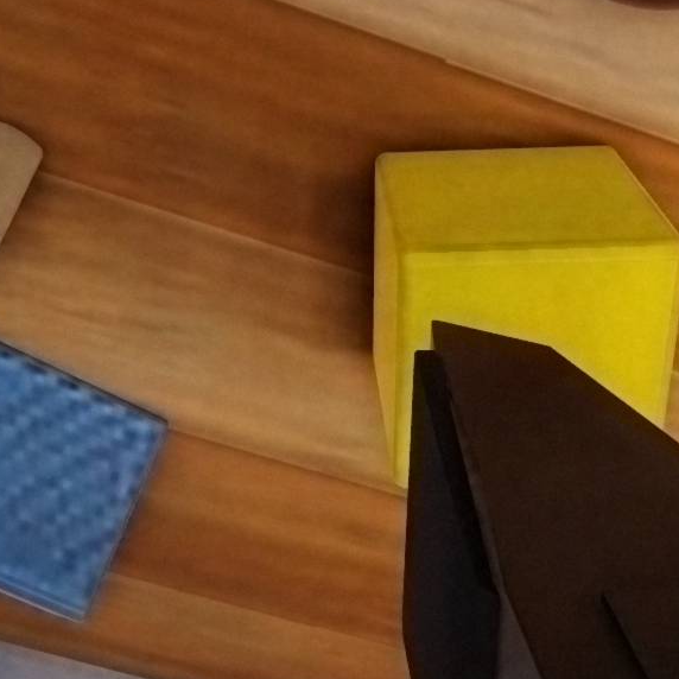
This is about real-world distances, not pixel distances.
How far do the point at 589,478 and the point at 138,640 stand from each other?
12.8 cm

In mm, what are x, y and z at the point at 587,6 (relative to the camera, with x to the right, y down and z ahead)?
(29, -38, 129)

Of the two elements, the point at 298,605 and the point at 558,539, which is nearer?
the point at 558,539

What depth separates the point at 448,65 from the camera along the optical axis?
0.132 m

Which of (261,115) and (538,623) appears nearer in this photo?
(538,623)

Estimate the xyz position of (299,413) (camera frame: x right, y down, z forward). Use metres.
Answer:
(-0.006, 0.010, 0.155)

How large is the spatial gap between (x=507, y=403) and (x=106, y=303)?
85 mm

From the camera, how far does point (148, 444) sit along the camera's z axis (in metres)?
0.152

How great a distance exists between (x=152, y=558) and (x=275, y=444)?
0.027 meters

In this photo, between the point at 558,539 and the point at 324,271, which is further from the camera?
the point at 324,271

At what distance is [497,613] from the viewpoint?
0.178 ft

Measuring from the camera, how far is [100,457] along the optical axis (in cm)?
14.9

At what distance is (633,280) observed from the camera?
4.51 inches

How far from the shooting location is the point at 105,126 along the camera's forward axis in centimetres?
13.3

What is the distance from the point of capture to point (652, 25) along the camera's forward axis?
0.429 feet

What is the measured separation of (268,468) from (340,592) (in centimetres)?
2.5

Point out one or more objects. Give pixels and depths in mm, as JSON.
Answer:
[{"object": "blue triangular block", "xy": [23, 503], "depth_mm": 144}]

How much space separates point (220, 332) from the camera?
148mm
